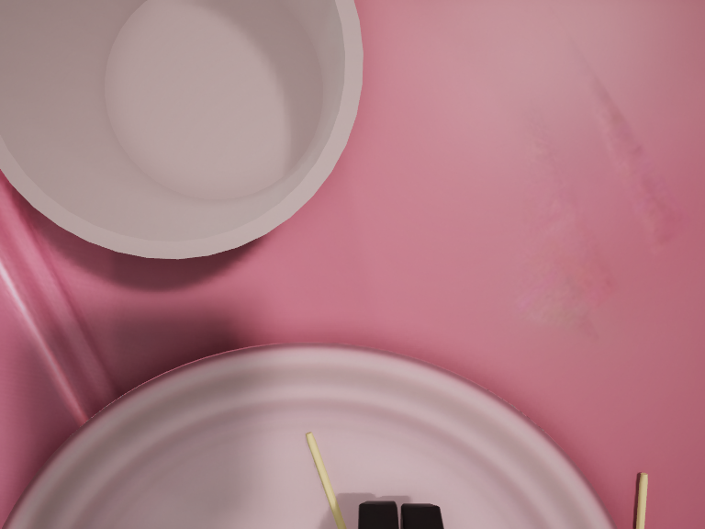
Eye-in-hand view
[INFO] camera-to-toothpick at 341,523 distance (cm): 18.2
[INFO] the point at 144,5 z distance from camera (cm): 17.2
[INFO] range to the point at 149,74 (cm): 17.3
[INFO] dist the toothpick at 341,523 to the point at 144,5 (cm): 12.5
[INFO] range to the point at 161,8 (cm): 17.2
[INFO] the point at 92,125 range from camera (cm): 16.5
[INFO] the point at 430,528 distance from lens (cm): 15.9
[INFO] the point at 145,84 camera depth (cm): 17.4
